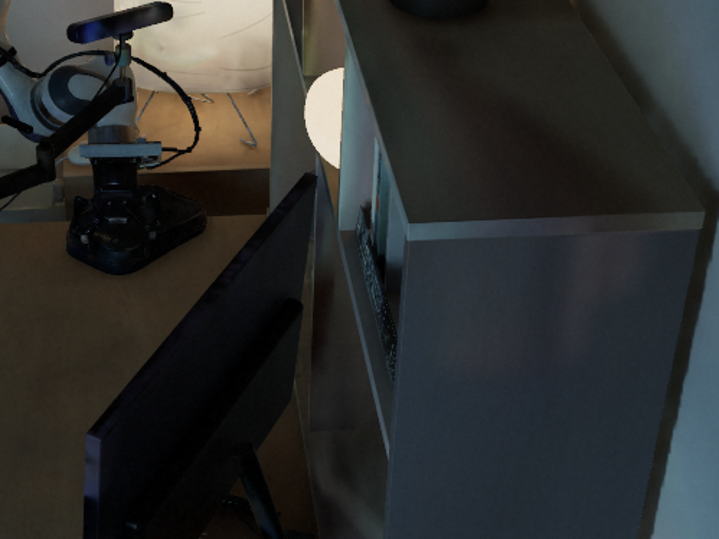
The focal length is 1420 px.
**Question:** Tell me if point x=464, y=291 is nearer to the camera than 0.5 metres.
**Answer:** Nope

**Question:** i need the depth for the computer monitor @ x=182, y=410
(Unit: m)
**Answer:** 1.51

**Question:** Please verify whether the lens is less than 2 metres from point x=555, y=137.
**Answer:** Yep

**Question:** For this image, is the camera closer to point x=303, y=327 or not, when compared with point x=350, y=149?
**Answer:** Nope

